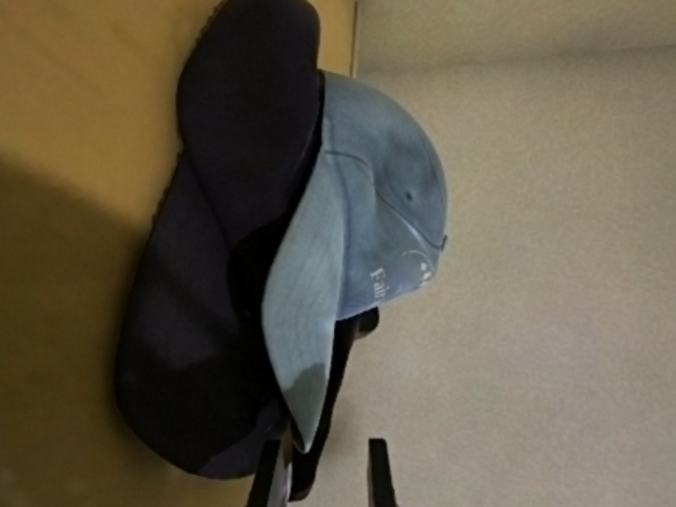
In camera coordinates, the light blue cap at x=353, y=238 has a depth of 18.4 cm.
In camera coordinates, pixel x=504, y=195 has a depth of 49.4 cm.
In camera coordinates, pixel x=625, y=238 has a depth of 44.5 cm.
